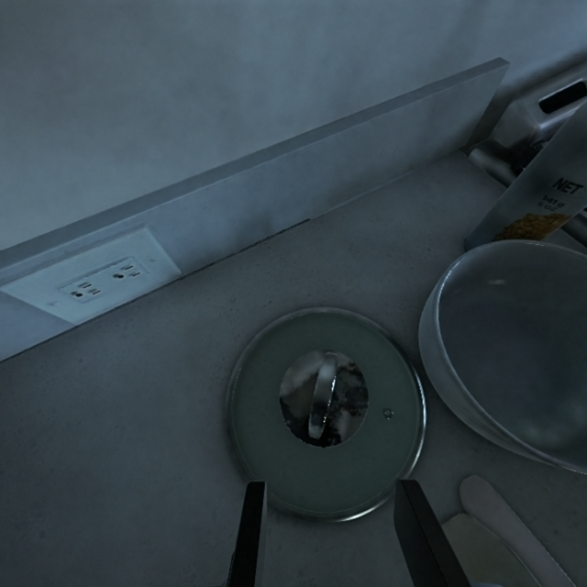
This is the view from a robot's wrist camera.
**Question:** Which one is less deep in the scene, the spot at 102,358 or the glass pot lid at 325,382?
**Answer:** Comparing the spot at 102,358 and the glass pot lid at 325,382, the smaller distance from the camera belongs to the glass pot lid at 325,382.

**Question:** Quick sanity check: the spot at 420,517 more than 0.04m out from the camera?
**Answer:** Yes

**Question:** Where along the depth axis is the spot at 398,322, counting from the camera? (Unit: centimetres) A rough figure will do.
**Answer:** From where the picture was taken, the spot at 398,322 is about 28cm away.

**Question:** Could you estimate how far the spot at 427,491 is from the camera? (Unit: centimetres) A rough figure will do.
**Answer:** Relative to the camera, the spot at 427,491 sits at a depth of 21cm.

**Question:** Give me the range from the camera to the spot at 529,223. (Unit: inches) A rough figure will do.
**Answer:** The spot at 529,223 is at a depth of 9in.

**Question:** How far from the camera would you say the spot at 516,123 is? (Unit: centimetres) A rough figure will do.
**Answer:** In this image, the depth of the spot at 516,123 is roughly 35cm.

